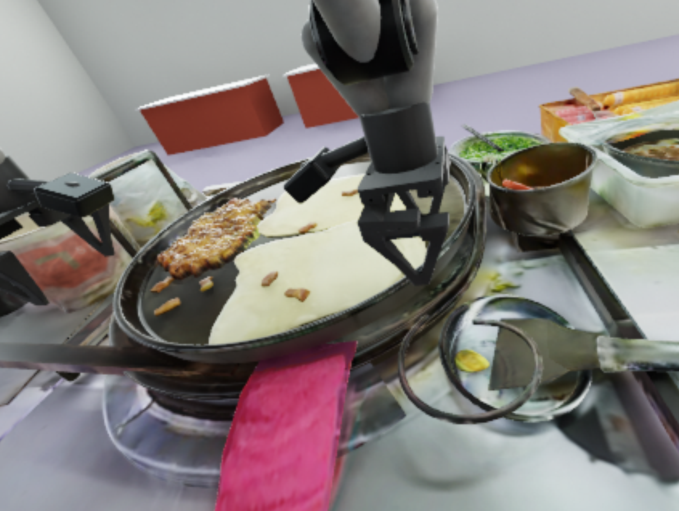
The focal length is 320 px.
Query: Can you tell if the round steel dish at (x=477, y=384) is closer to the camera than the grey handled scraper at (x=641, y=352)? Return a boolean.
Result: False
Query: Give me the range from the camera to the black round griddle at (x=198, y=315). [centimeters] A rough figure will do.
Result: The range from the camera to the black round griddle at (x=198, y=315) is 48 centimetres.
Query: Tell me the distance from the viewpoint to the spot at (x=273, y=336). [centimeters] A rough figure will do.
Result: The spot at (x=273, y=336) has a depth from the camera of 35 centimetres.
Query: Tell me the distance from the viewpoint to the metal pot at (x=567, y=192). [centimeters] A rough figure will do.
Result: Relative to the camera, the metal pot at (x=567, y=192) sits at a depth of 37 centimetres.
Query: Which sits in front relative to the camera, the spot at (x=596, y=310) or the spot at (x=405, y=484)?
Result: For the spot at (x=596, y=310) versus the spot at (x=405, y=484), closer to the camera is the spot at (x=405, y=484).
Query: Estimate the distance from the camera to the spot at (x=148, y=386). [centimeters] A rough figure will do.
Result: The scene depth at the spot at (x=148, y=386) is 42 centimetres.
